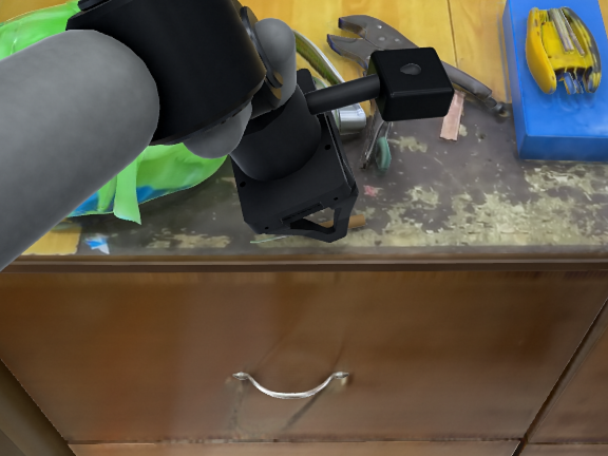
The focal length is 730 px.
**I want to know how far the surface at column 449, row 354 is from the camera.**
The photo places the surface at column 449, row 354 at a depth of 67.4 cm.

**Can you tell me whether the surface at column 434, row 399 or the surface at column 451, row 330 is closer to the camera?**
Of the surface at column 434, row 399 and the surface at column 451, row 330, the one in front from the camera's view is the surface at column 451, row 330.

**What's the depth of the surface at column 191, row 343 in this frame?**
The surface at column 191, row 343 has a depth from the camera of 66.1 cm.

